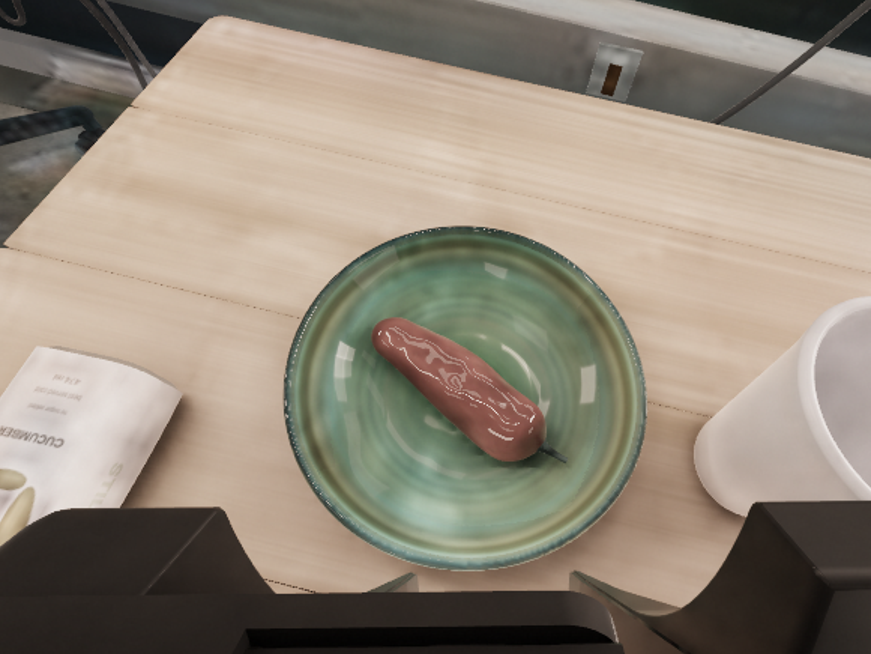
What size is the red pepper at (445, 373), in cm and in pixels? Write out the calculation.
Physical span ≈ 12.2 cm
Opposite edges: (382, 320), (538, 452)
Span in the image = √((538 − 382)² + (452 − 320)²) = 204 px
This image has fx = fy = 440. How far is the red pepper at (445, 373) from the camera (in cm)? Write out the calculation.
Depth = focal length × physical span / span in the image = 440 × 12.2 / 204 = 26.3 cm
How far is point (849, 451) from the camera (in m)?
0.25
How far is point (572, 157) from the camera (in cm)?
39.9
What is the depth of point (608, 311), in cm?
27.3
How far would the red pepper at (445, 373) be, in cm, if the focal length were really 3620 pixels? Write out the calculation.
Depth = focal length × physical span / span in the image = 3620 × 12.2 / 204 = 216.5 cm
